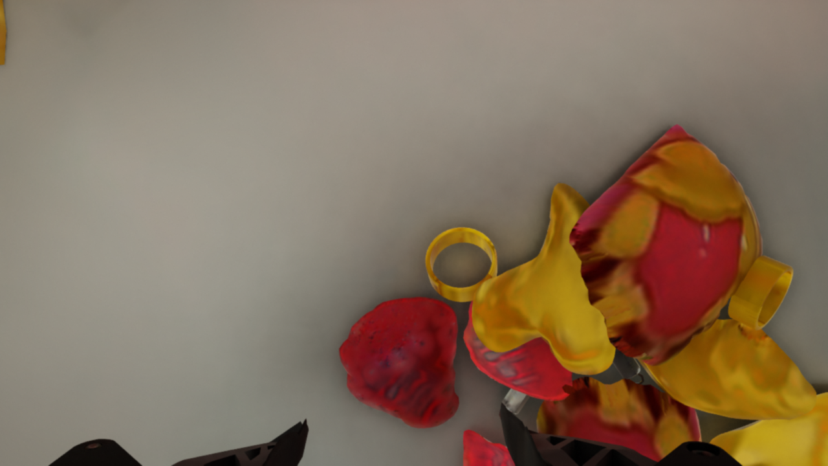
the yellow hoop at pixel (767, 279) side relative to gripper (left/right) = Right
left-right and up-down from the tool axis to the surface at (599, 319) = 0.068m right, then 0.019m up
gripper-frame in-plane gripper move to the surface at (781, 456) = 0.139m right, then 0.034m down
the surface at (566, 414) lateral offset relative to the gripper = 0.055m right
the yellow hoop at pixel (767, 279) forward separation from the gripper tips along the gripper's pointing direction = 0.032m
the surface at (566, 414) along-axis offset from the gripper tips = 0.036m
